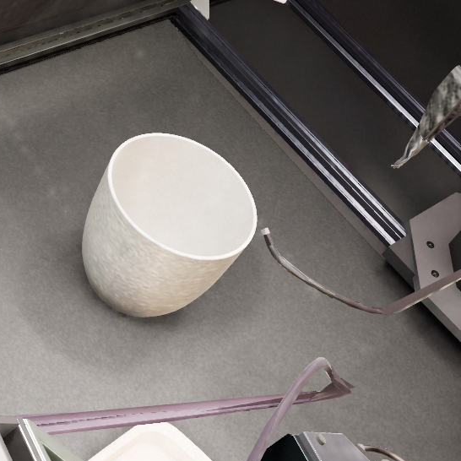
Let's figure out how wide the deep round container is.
Probably around 11.6 centimetres.

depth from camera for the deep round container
It's 102.5 centimetres away.

